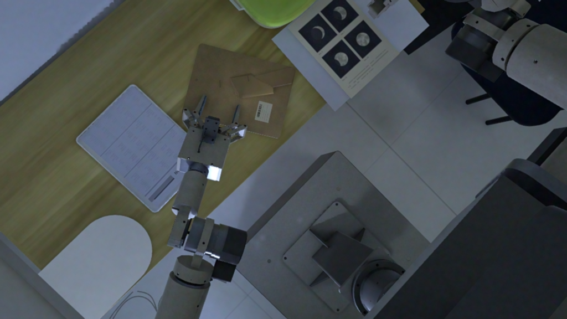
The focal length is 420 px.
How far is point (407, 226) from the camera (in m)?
1.385
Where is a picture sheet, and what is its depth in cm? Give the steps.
Position in the image: (352, 37)
Edges: (312, 5), (375, 75)
Apparent size = √((375 − 312)² + (75 − 5)²) = 94 px
Real size ≈ 20.8 cm
Distance from the camera = focal length × real size / apparent size = 420 × 20.8 / 94 = 92.9 cm
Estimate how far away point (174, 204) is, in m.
0.700
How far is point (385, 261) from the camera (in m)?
0.930
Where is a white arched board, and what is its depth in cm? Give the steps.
Position in the image: (123, 257)
Edges: (65, 299), (140, 224)
Apparent size = √((140 − 65)² + (299 − 224)²) = 106 px
Real size ≈ 20.7 cm
Distance from the camera = focal length × real size / apparent size = 420 × 20.7 / 106 = 82.0 cm
